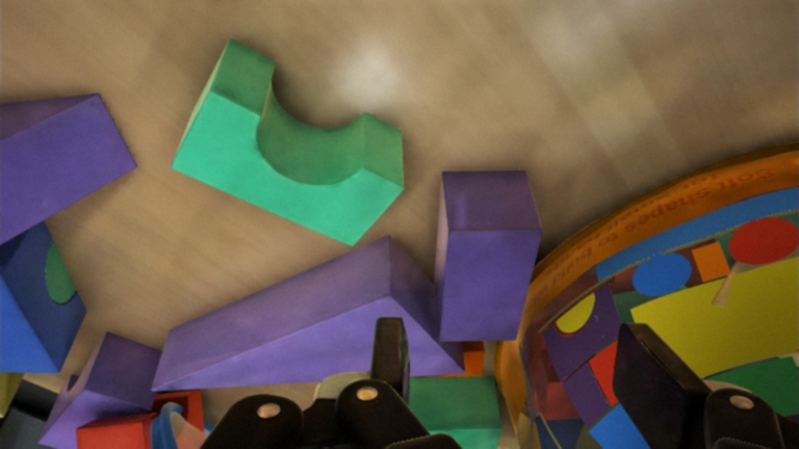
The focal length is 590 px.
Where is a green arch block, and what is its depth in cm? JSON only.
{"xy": [237, 155], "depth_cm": 20.2}
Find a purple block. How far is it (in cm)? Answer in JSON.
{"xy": [490, 290], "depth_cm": 25.6}
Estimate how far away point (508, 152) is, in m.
0.250
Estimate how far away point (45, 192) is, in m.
0.226
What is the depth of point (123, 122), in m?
0.235
